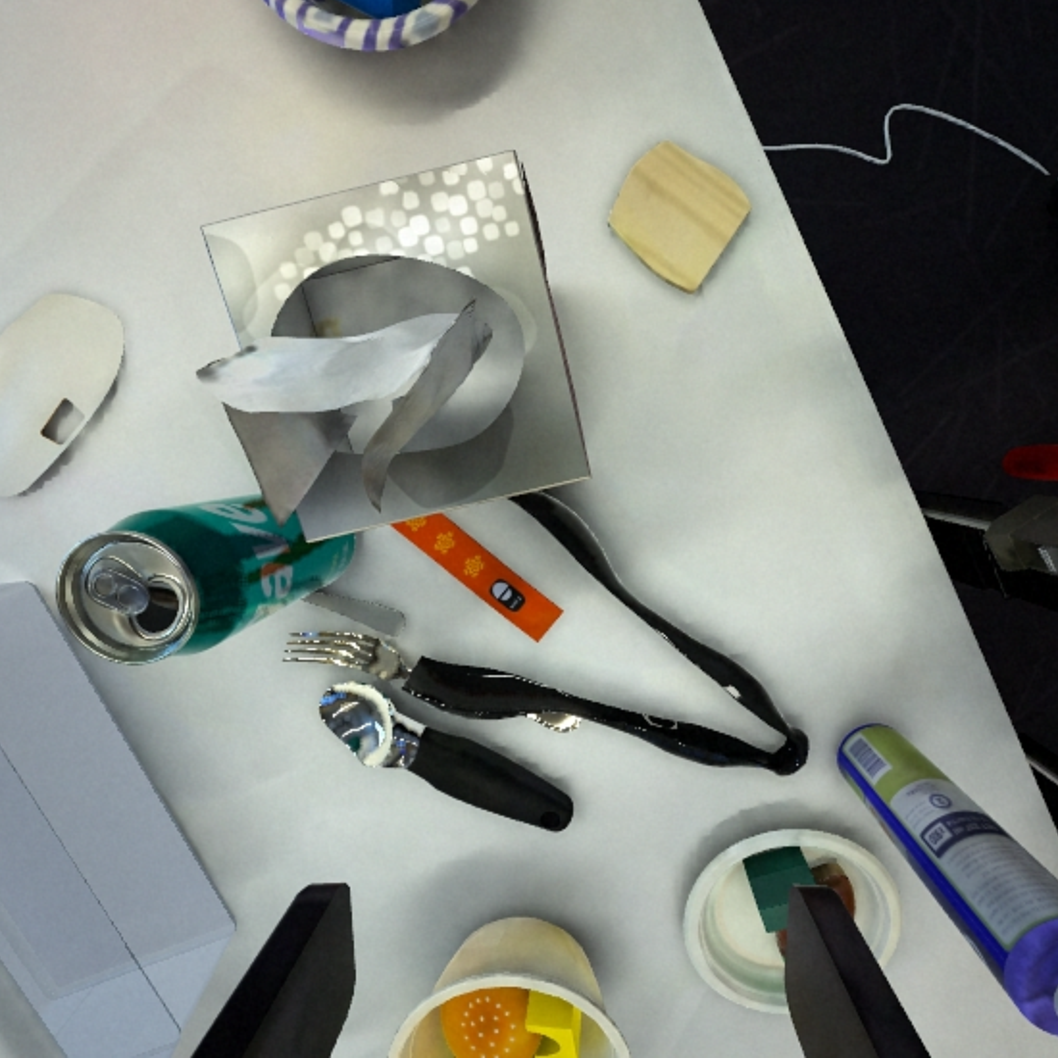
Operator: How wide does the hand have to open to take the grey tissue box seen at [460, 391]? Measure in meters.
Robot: 0.101 meters
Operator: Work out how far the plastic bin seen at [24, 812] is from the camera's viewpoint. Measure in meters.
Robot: 0.250 meters
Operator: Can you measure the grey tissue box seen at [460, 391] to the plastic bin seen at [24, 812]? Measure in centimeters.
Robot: 33.3 centimeters
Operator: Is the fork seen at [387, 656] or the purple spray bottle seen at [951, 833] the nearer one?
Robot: The purple spray bottle
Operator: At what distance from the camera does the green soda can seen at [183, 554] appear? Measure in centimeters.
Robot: 18.2 centimeters
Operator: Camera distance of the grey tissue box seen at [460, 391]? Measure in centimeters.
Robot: 21.0 centimeters
